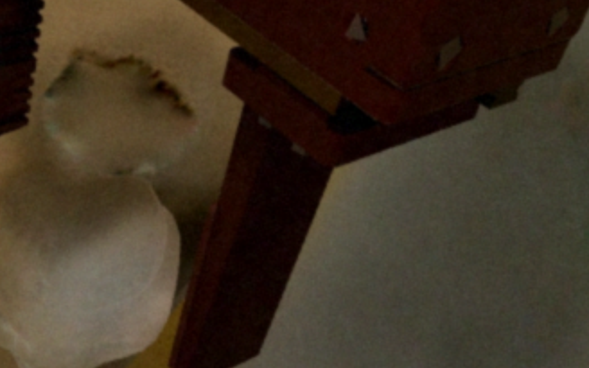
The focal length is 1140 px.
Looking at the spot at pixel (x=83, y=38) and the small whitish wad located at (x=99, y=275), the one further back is the spot at pixel (x=83, y=38).
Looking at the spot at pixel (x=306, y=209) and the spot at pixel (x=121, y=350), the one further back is the spot at pixel (x=121, y=350).
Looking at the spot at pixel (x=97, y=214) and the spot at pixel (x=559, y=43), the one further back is the spot at pixel (x=97, y=214).
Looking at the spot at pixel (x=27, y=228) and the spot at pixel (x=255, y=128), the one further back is the spot at pixel (x=27, y=228).
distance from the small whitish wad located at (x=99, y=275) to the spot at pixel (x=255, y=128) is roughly 76 mm
